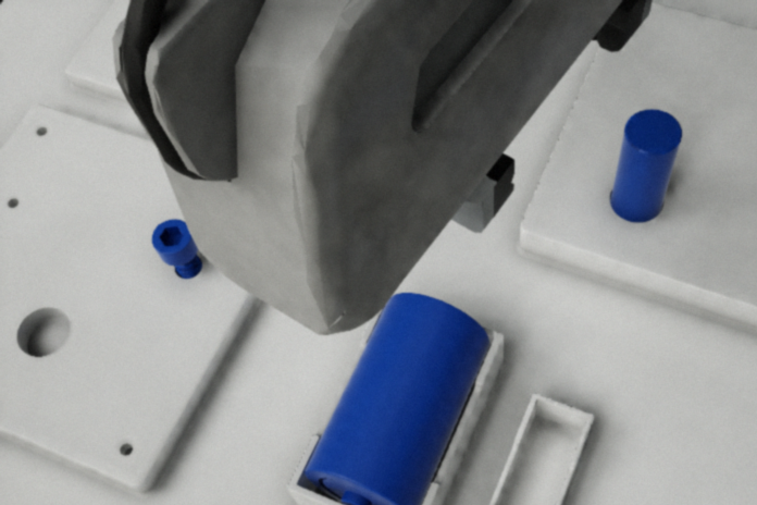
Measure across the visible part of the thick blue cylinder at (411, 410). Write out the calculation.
True size ~ 3.2 cm
Edges: (348, 381), (452, 430)
Size in the image = sqrt((452 - 348)**2 + (430 - 381)**2) = 115 px
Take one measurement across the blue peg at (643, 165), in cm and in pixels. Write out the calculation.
True size ~ 1.6 cm
Edges: (618, 158), (670, 173)
Size in the image = sqrt((670 - 618)**2 + (173 - 158)**2) = 54 px
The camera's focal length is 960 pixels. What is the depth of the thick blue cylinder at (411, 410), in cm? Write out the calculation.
Distance = focal length * true size / size in the image = 960 * 3.2 / 115 = 26.7 cm
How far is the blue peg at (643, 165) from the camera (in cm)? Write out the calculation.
Distance = focal length * true size / size in the image = 960 * 1.6 / 54 = 28.4 cm
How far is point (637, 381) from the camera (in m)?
0.29
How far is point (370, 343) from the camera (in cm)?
27.5
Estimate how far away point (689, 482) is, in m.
0.28
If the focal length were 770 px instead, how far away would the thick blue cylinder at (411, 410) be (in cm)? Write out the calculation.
Distance = focal length * true size / size in the image = 770 * 3.2 / 115 = 21.4 cm
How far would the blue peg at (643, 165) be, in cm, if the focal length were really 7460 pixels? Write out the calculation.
Distance = focal length * true size / size in the image = 7460 * 1.6 / 54 = 221.0 cm
